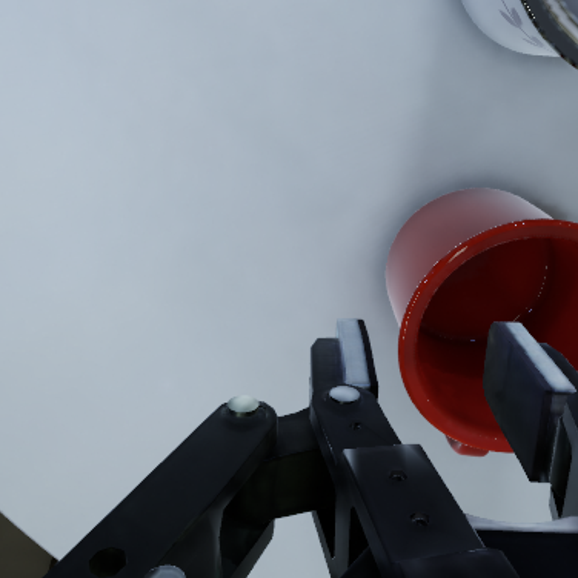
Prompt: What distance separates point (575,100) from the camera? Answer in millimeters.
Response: ~275 mm.

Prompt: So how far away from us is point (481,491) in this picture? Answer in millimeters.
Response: ~351 mm.

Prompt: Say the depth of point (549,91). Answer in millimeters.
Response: ~274 mm.

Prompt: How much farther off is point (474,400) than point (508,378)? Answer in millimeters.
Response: ~117 mm.

